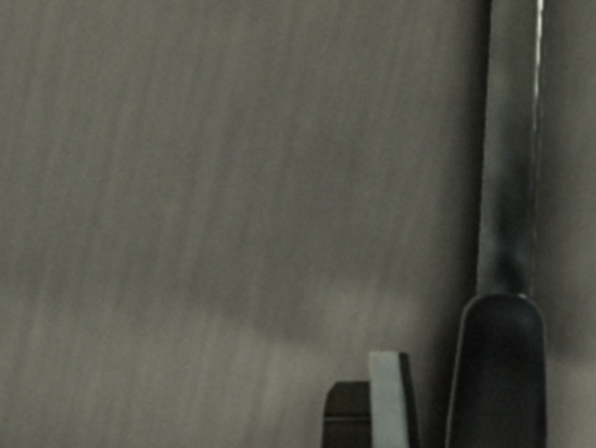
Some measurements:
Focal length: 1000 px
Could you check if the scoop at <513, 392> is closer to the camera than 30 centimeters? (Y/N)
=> Y.
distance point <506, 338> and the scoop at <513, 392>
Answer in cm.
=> Around 1.0 centimeters, point to point.
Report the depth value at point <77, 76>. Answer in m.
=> Maybe 0.202 meters.
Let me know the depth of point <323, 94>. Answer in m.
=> 0.196 meters from the camera.
